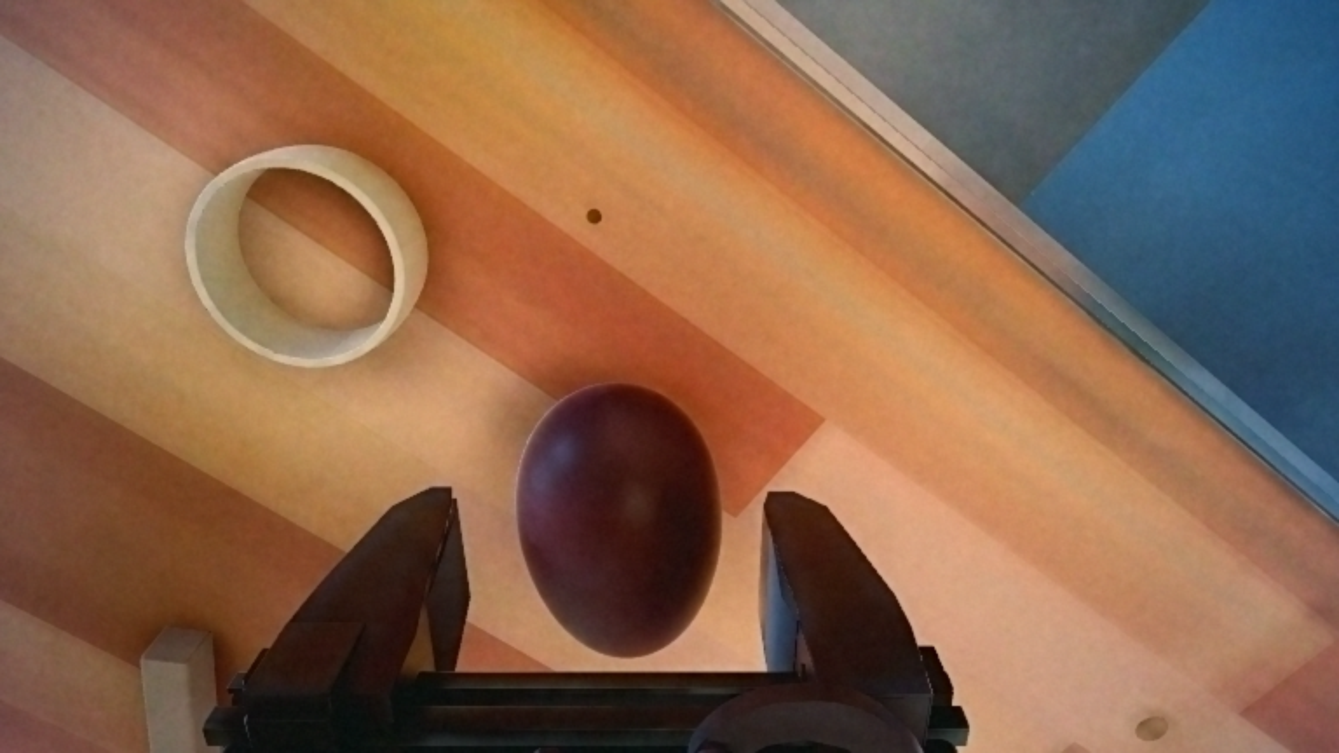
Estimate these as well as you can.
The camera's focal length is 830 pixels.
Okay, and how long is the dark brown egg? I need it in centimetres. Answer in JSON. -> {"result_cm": 5.2}
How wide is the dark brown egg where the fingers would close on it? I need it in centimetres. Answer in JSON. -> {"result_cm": 3.7}
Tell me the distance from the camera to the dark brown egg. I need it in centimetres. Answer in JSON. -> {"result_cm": 14.0}
